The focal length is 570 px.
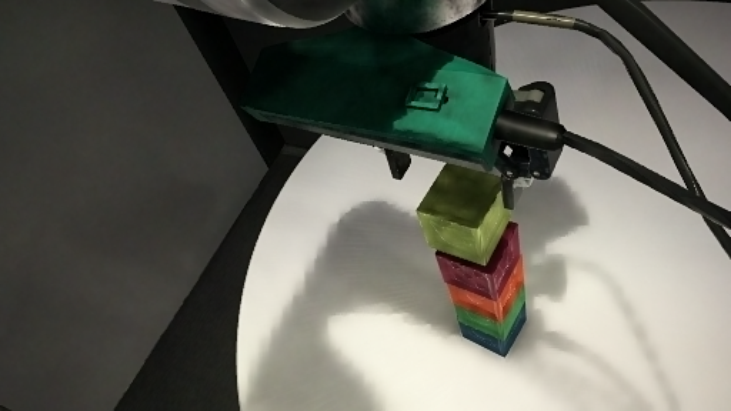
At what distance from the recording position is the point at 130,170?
1.46 m

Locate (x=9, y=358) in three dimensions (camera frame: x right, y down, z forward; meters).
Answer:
(-0.785, 0.338, 1.259)

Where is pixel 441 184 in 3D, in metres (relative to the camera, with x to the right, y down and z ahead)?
(0.062, -0.017, 0.466)

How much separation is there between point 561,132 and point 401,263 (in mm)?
529

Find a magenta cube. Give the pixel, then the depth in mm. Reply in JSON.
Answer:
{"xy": [471, 281], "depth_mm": 503}

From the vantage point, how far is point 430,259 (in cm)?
74.0

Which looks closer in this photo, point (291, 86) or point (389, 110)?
point (389, 110)

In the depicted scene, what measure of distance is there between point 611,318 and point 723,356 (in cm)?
10.8

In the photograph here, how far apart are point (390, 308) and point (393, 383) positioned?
9.4 cm

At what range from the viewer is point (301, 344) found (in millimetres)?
711

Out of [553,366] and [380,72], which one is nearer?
[380,72]

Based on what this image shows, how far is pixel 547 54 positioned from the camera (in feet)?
3.01

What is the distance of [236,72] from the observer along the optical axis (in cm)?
175.6

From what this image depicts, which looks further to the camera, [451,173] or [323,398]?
[323,398]

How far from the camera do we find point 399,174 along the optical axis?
44.6 cm

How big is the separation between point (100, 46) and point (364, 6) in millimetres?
1236

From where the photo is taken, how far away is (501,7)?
1221 millimetres

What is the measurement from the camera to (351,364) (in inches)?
26.69
